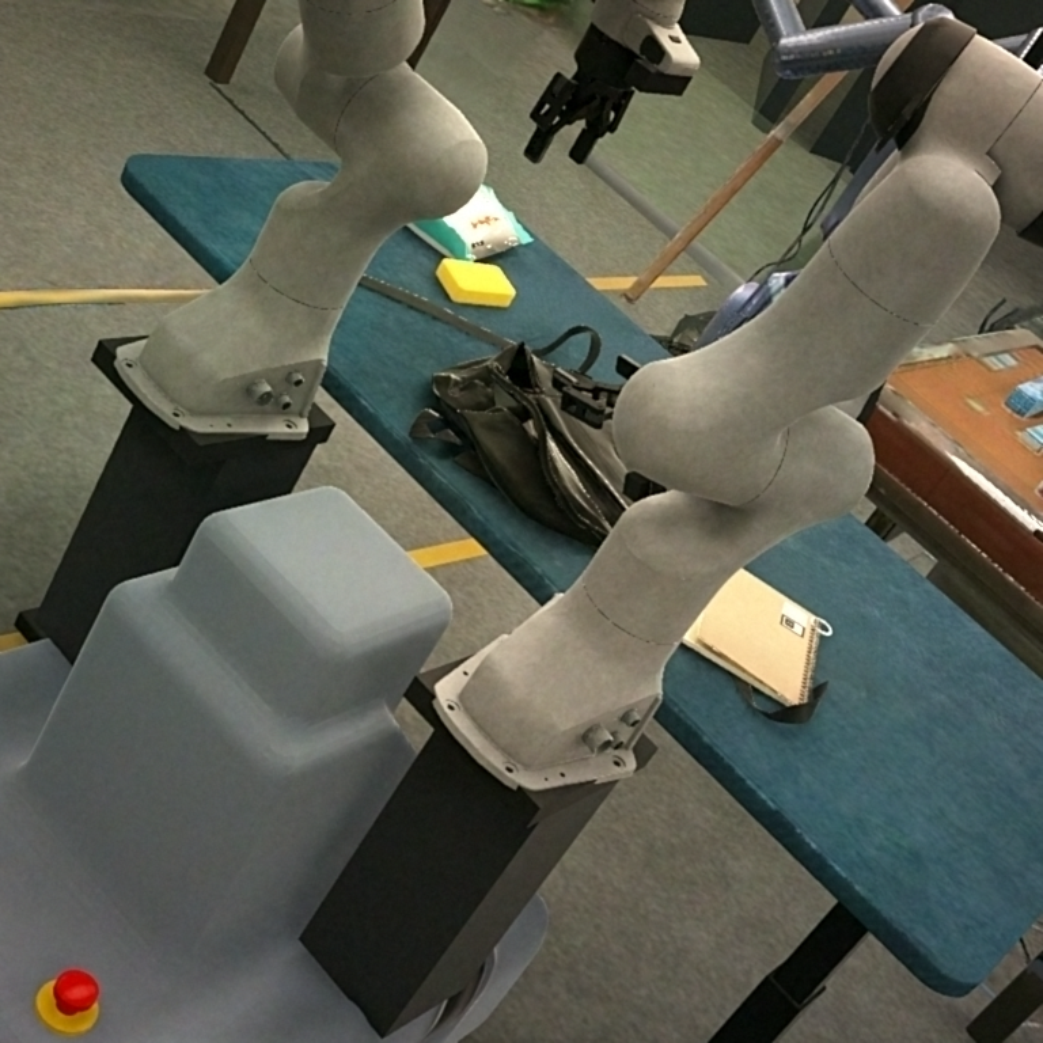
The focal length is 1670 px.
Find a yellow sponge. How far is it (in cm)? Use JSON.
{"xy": [451, 273], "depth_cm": 226.9}
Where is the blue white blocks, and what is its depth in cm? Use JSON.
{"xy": [1027, 406], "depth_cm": 312.6}
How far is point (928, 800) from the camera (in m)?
1.854
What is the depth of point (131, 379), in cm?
167.6
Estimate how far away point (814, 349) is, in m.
1.335
